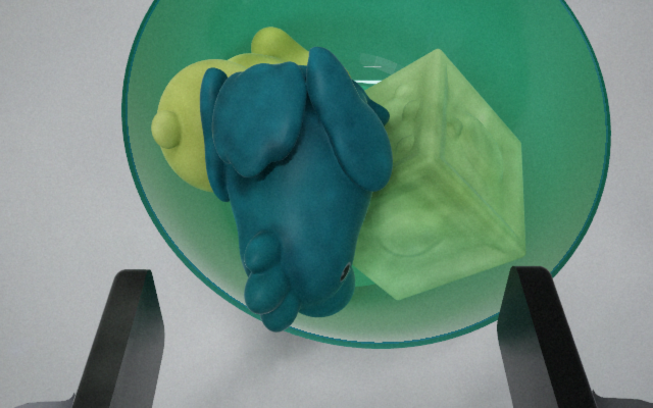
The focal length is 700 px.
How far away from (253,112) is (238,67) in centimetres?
5.4

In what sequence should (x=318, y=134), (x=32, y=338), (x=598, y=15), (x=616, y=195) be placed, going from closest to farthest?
(x=318, y=134) < (x=32, y=338) < (x=616, y=195) < (x=598, y=15)

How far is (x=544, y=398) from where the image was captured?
111mm

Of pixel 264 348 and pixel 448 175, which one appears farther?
pixel 264 348

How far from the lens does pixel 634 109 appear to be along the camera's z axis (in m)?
0.314

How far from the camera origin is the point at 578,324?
0.285 metres

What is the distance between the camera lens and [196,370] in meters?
0.271

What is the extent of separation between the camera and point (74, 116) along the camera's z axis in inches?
11.75

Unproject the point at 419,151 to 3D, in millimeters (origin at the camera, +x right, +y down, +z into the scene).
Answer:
(27, -15, 207)

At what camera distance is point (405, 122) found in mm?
226

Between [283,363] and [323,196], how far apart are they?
4.31 inches

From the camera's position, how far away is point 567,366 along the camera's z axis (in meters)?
0.110

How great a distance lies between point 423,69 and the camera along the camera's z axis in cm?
23.5

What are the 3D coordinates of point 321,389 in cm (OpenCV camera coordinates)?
(-0.2, 7.2, 27.2)

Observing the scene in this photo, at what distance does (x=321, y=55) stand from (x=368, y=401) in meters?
0.147

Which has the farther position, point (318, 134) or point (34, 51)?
point (34, 51)

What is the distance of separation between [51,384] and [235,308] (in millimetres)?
74
